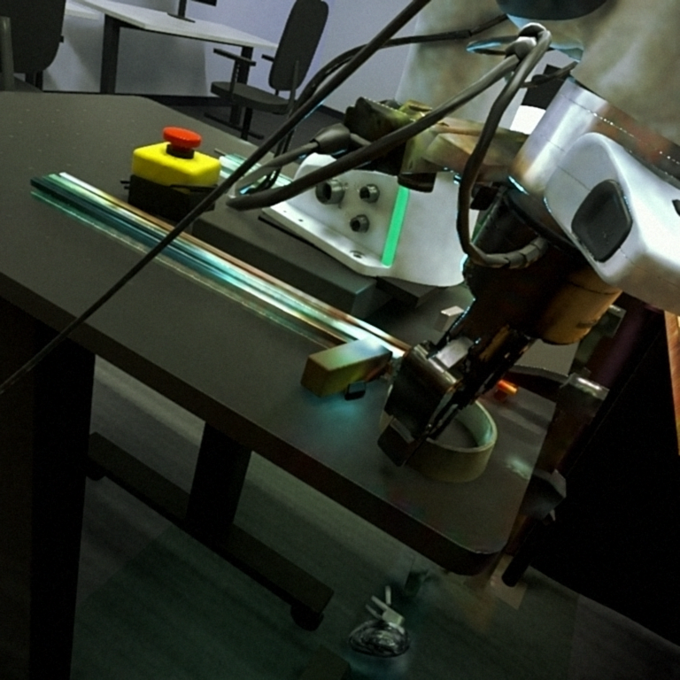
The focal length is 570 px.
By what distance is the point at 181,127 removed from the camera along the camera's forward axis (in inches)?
38.56

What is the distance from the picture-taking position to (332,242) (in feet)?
1.773

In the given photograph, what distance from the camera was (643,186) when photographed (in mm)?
209

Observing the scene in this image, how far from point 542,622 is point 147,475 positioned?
99.0cm

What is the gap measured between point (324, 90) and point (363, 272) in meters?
0.275

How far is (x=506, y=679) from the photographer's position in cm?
120.2

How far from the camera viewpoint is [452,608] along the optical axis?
1.316 meters

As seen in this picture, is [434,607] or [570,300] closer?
[570,300]

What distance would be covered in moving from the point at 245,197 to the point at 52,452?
53.2 cm

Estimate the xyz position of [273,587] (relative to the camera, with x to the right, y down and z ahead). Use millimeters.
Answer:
(-133, 494, 1132)

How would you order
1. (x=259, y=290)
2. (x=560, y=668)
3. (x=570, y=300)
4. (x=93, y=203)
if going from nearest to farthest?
(x=570, y=300), (x=259, y=290), (x=93, y=203), (x=560, y=668)

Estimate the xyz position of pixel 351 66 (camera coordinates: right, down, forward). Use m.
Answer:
(0.005, -0.115, 0.239)

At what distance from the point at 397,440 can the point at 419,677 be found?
3.351 ft

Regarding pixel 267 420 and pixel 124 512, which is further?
pixel 124 512

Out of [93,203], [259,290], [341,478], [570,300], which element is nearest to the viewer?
[570,300]

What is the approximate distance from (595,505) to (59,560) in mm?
1162

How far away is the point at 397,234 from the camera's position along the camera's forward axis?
51.3cm

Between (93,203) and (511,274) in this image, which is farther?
(93,203)

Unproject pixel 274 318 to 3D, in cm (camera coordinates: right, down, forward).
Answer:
(-5.6, -1.9, 49.0)

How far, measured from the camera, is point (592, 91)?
0.761 feet

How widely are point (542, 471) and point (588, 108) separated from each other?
33.9cm

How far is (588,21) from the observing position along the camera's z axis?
0.789 ft

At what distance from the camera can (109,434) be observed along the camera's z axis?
4.856 ft
